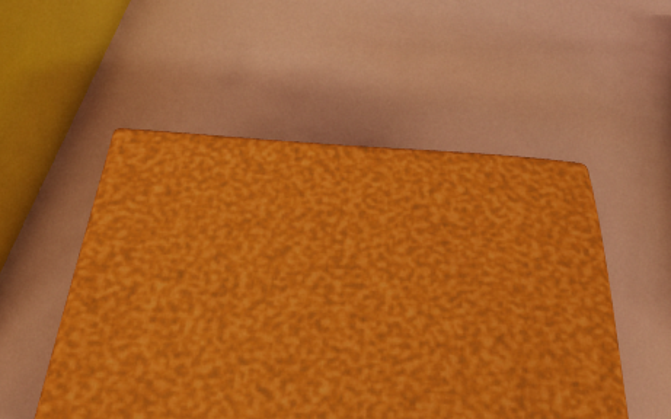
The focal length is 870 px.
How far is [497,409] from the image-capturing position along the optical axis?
99 mm

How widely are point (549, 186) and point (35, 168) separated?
0.12 m

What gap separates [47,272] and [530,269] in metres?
0.11

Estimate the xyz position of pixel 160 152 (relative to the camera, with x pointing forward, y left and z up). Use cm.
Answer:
(11.9, 2.4, 0.8)

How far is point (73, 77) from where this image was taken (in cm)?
21.4

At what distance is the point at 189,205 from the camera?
11.4 cm

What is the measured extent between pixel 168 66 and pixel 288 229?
13.5 cm

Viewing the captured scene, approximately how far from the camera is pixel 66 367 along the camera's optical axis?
99 mm

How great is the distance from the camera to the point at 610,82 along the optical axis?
0.24m

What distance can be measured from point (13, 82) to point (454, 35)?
0.424 feet

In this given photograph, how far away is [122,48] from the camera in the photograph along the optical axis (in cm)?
23.9

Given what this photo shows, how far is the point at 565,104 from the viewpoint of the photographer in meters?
0.24

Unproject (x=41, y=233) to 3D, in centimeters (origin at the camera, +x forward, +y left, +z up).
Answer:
(19.0, 6.4, -0.5)

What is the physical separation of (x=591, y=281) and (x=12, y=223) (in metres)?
0.13

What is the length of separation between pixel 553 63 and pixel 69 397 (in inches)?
7.43

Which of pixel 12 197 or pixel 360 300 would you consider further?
pixel 12 197

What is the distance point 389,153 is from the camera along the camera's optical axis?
121 mm

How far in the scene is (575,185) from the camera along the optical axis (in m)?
0.12

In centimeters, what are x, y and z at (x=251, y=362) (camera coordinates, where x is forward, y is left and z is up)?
(10.2, 1.0, -1.8)
